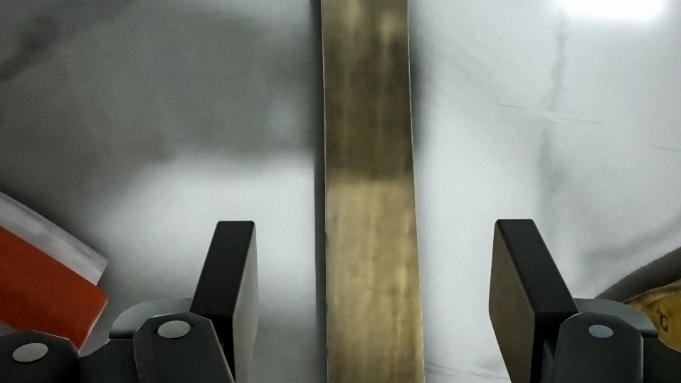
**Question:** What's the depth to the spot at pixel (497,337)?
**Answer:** 16.4 centimetres

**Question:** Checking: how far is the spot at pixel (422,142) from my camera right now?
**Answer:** 22.9 centimetres

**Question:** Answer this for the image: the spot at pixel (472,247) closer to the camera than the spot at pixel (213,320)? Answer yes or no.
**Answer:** No

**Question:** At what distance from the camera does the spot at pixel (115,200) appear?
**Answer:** 23.5 centimetres

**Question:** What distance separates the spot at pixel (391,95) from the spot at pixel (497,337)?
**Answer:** 7.3 centimetres

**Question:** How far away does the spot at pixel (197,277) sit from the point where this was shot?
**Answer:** 24.4 centimetres

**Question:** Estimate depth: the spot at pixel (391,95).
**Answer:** 21.4 centimetres

